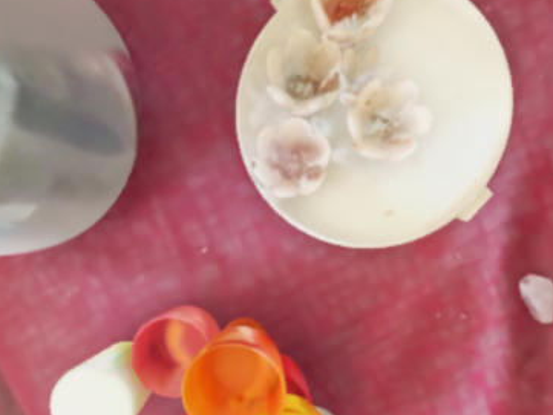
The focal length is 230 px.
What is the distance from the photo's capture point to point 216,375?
74 mm

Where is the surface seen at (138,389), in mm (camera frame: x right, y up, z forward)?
(-48, -65, 75)

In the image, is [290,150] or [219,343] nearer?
[219,343]

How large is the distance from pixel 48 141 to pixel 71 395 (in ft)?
0.265

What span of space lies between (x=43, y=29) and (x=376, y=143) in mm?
100

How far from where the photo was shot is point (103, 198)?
90mm

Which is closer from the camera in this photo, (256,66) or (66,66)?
(66,66)

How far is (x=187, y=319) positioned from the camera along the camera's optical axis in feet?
0.255

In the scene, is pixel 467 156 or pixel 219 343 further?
pixel 467 156

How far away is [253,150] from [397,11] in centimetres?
7.1

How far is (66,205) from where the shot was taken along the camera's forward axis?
0.257ft

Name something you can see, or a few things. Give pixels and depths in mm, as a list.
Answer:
- orange cap [218, 395]: 73 mm
- pale pink flower [389, 141]: 85 mm
- white cap [101, 409]: 71 mm

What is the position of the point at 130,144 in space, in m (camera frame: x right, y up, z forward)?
(-0.055, 0.023, 0.093)

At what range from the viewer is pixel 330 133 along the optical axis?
0.301 feet

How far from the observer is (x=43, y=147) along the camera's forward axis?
0.065 metres

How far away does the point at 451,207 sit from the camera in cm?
8.4

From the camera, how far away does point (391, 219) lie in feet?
0.286
